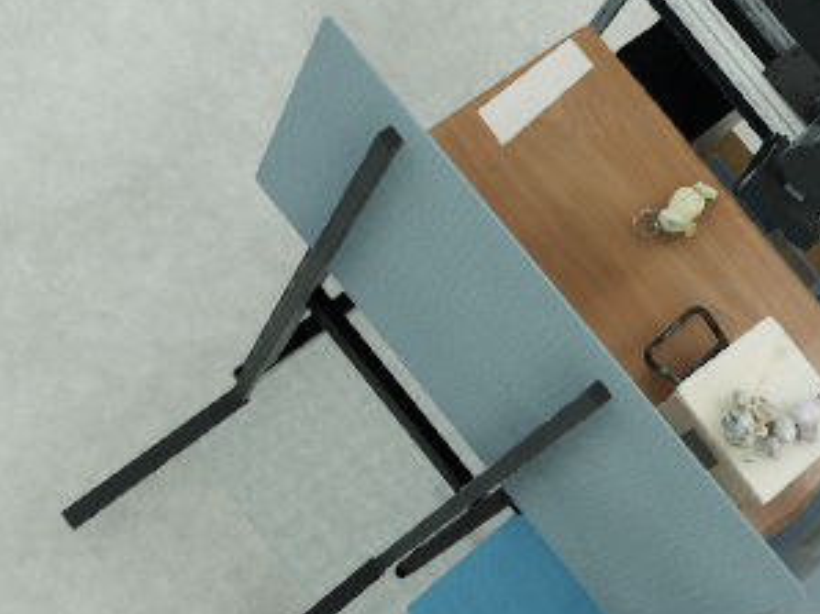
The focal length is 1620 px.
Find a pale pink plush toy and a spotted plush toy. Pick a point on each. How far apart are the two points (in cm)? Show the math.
Pale pink plush toy: at (802, 414), depth ≈ 167.6 cm
Spotted plush toy: at (755, 411), depth ≈ 166.0 cm
Difference across the image ≈ 5.1 cm
Depth difference = 167.6 - 166.0 = 1.6 cm
Total distance = √(difference across the image² + depth difference²) = √(5.1² + 1.6²) = 5.3 cm
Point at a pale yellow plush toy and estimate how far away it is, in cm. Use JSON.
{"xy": [683, 202], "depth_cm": 185.0}
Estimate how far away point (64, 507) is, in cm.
215.7
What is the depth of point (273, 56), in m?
2.52
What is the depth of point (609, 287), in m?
1.81
